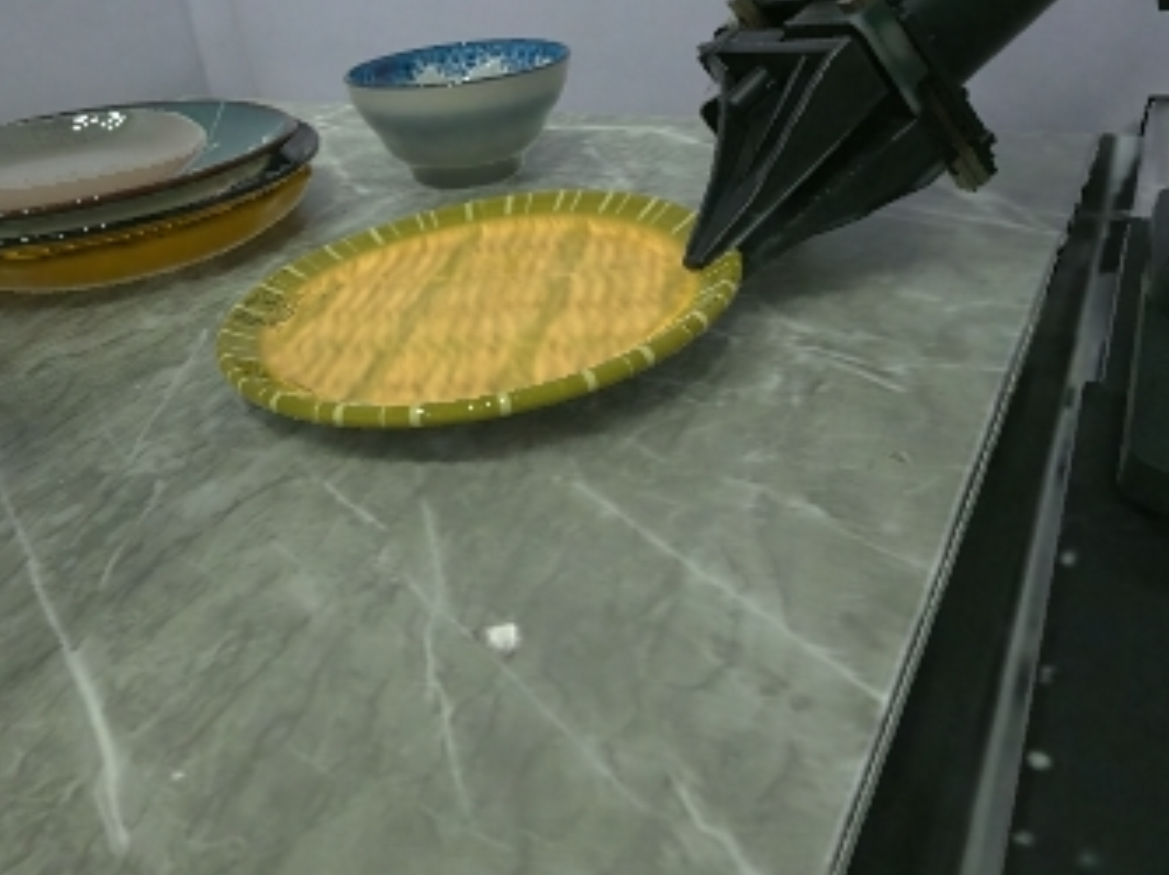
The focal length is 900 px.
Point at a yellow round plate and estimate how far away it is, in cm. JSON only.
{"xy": [488, 302], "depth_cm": 32.3}
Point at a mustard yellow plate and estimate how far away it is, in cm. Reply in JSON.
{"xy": [127, 253], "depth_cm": 38.6}
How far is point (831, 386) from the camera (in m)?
0.268
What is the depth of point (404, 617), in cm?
20.3
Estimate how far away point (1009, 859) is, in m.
0.139
